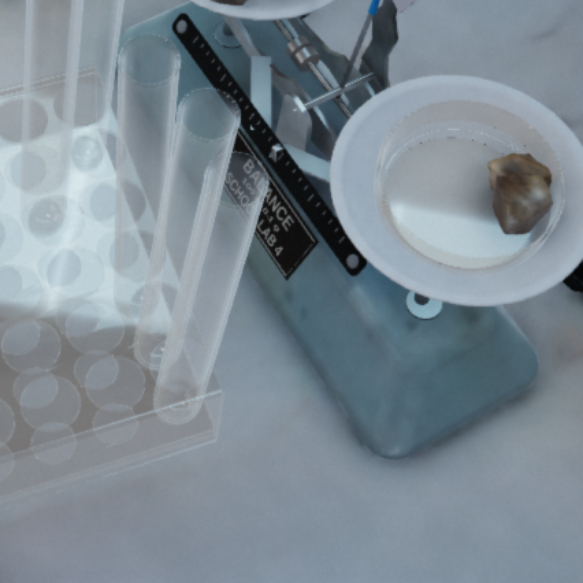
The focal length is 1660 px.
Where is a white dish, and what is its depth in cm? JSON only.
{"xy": [450, 173], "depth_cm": 51.8}
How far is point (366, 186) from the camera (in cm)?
51.2
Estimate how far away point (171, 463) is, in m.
0.57
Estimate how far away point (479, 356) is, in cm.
56.7
